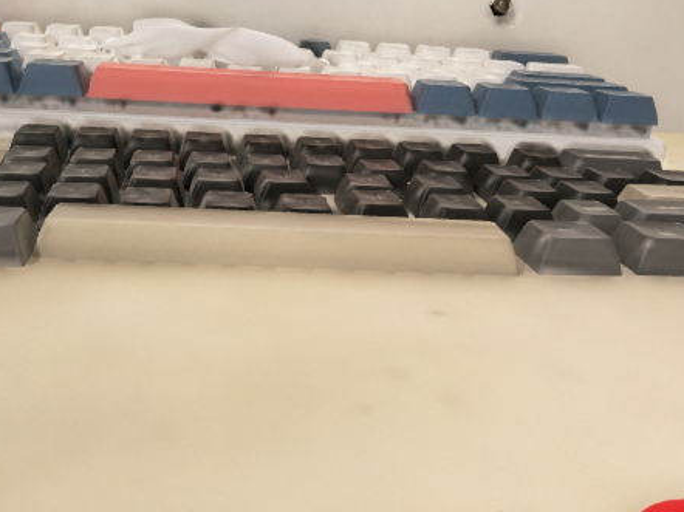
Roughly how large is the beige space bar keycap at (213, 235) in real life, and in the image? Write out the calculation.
Physical size ≈ 11.5 cm
Opposite edges: (40, 229), (513, 248)
Size in the image = √((513 - 40)² + (248 - 229)²) = 473 px
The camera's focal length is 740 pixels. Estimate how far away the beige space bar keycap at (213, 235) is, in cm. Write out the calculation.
Depth = focal length · physical size / size in the image = 740 · 11.5 / 473 = 18.0 cm
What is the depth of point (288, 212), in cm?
19.2
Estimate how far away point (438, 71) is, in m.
0.306
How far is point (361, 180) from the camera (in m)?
0.226
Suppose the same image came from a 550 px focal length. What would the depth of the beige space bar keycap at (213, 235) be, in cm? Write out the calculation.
Depth = focal length · physical size / size in the image = 550 · 11.5 / 473 = 13.4 cm
